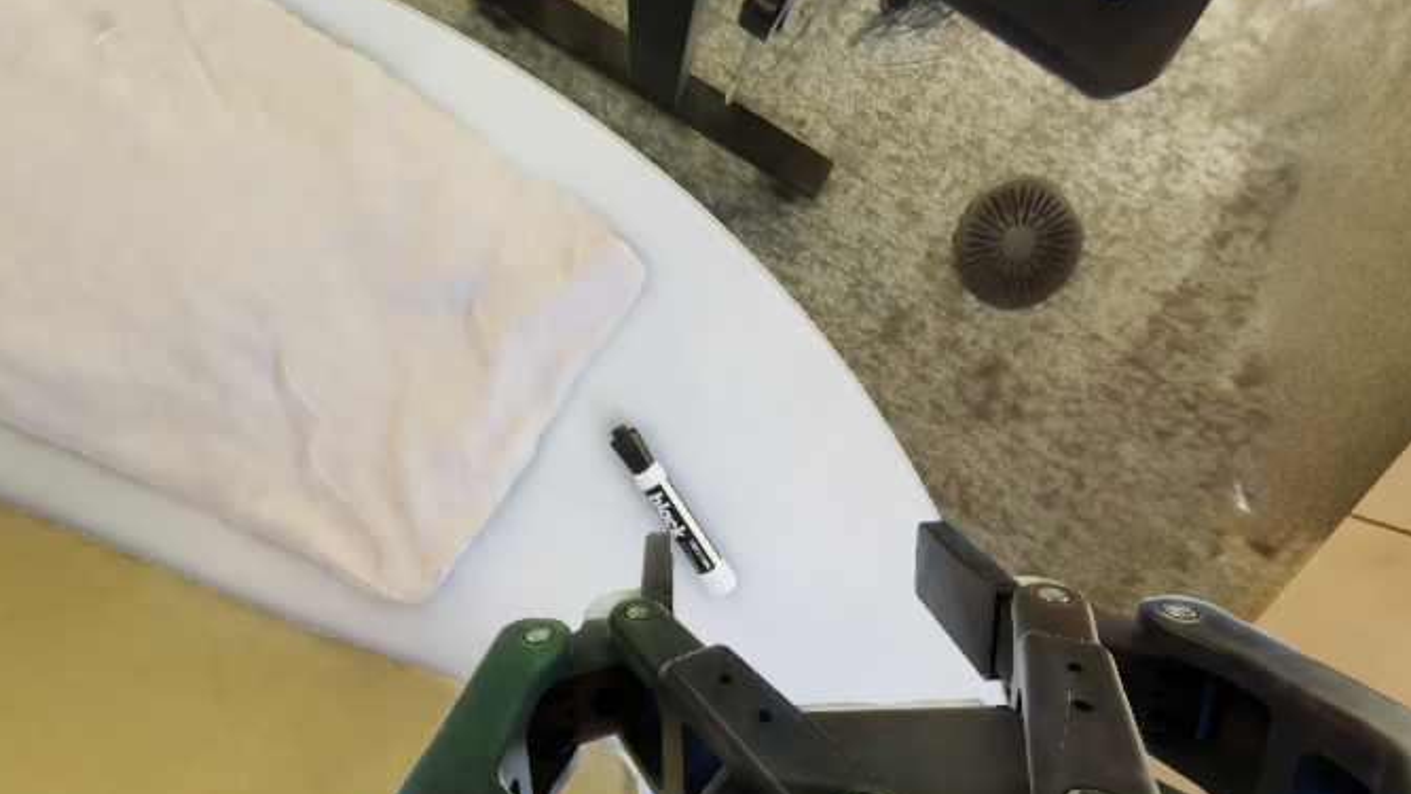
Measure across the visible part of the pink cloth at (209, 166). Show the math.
Physical span ≈ 28.2 cm
Edges: (34, 435), (305, 21)
Apparent span = √((305 - 34)² + (435 - 21)²) = 495 px
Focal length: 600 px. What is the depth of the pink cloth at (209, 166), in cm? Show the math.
Distance = focal length · physical span / apparent span = 600 · 28.2 / 495 = 34.2 cm
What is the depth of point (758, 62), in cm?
98.2
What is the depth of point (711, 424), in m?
0.366
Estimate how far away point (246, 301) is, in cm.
33.7
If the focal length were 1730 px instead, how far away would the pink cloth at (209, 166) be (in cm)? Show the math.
Distance = focal length · physical span / apparent span = 1730 · 28.2 / 495 = 98.6 cm
